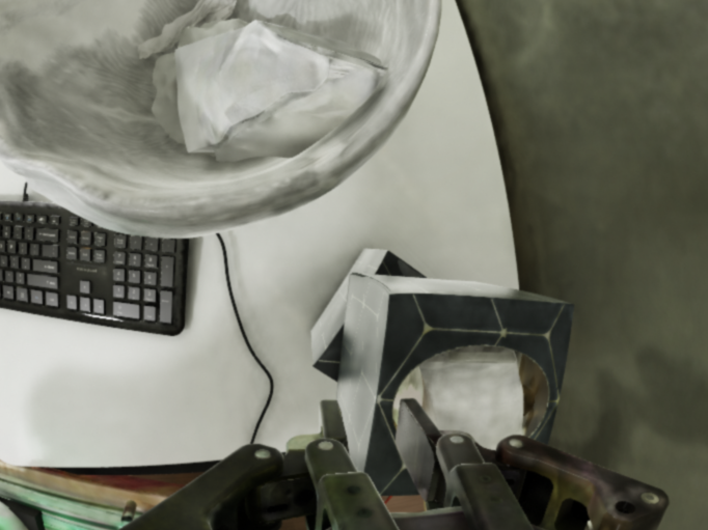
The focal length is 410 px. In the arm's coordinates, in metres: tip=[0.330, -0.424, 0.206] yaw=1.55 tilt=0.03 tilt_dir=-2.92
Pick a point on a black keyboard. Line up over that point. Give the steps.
Black keyboard: pixel (51, 254)
Spot straight below the gripper: (328, 325)
Offset right in the picture ≈ -0.318 m
Offset up in the picture ≈ 0.054 m
Picture right, in the arm's axes = (cos(yaw), sin(yaw)) = (cos(1.55), sin(1.55)) = (0.021, 1.000)
Picture up, in the arm's axes = (-sin(yaw), cos(yaw)) = (-1.000, 0.021)
Move = offset right · picture right + offset up · picture up = -0.318 · (0.021, 1.000) + 0.054 · (-1.000, 0.021) = (-0.061, -0.317) m
New position = tip + move = (0.330, -0.424) + (-0.061, -0.317) = (0.269, -0.741) m
Length of the move = √((-0.061)² + (-0.317)²) = 0.323 m
Lined up already (within 0.02 m)? 0.323 ≥ 0.02, so no
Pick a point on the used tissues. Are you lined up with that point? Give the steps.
Used tissues: pixel (207, 110)
Spot straight below the gripper: (328, 325)
Offset right in the picture ≈ -0.087 m
Offset up in the picture ≈ 0.151 m
Picture right, in the arm's axes = (cos(yaw), sin(yaw)) = (cos(1.55), sin(1.55)) = (0.021, 1.000)
Picture up, in the arm's axes = (-sin(yaw), cos(yaw)) = (-1.000, 0.021)
Move = offset right · picture right + offset up · picture up = -0.087 · (0.021, 1.000) + 0.151 · (-1.000, 0.021) = (-0.153, -0.084) m
New position = tip + move = (0.330, -0.424) + (-0.153, -0.084) = (0.177, -0.508) m
Length of the move = √((-0.153)² + (-0.084)²) = 0.175 m
Lined up (within 0.02 m)? 0.175 ≥ 0.02, so no
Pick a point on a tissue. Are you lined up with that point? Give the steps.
Tissue: pixel (171, 31)
Spot straight below the gripper: (328, 325)
Offset right in the picture ≈ -0.142 m
Offset up in the picture ≈ 0.252 m
Picture right, in the arm's axes = (cos(yaw), sin(yaw)) = (cos(1.55), sin(1.55)) = (0.021, 1.000)
Picture up, in the arm's axes = (-sin(yaw), cos(yaw)) = (-1.000, 0.021)
Move = offset right · picture right + offset up · picture up = -0.142 · (0.021, 1.000) + 0.252 · (-1.000, 0.021) = (-0.255, -0.137) m
New position = tip + move = (0.330, -0.424) + (-0.255, -0.137) = (0.075, -0.561) m
Length of the move = √((-0.255)² + (-0.137)²) = 0.289 m
Lined up (within 0.02 m)? 0.289 ≥ 0.02, so no
